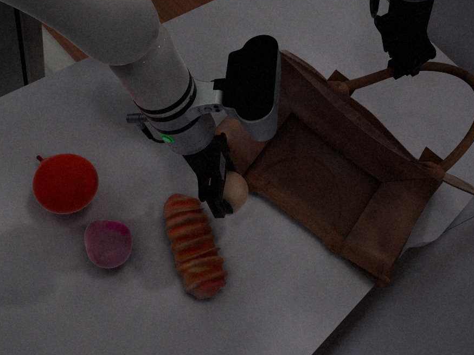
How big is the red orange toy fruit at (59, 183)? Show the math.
Physical size ≈ 8.2 cm
Edge pixels: (32, 183), (98, 183)
Size in pixels = 98 - 32 = 66 px
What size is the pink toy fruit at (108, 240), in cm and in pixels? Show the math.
Physical size ≈ 6.2 cm
Edge pixels: (108, 220), (108, 268)
Size in pixels = 268 - 220 = 48 px
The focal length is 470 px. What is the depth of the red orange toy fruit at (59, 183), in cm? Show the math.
Distance = focal length * physical size / size in pixels = 470 * 8.2 / 66 = 58.4 cm
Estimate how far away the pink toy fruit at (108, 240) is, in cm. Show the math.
Distance = focal length * physical size / size in pixels = 470 * 6.2 / 48 = 60.7 cm
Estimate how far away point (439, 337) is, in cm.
46.6
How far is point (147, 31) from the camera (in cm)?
32.1
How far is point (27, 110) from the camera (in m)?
0.710
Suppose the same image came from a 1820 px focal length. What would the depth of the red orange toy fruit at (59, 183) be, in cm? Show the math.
Distance = focal length * physical size / size in pixels = 1820 * 8.2 / 66 = 226.1 cm
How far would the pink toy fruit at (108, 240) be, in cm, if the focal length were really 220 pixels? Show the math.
Distance = focal length * physical size / size in pixels = 220 * 6.2 / 48 = 28.4 cm
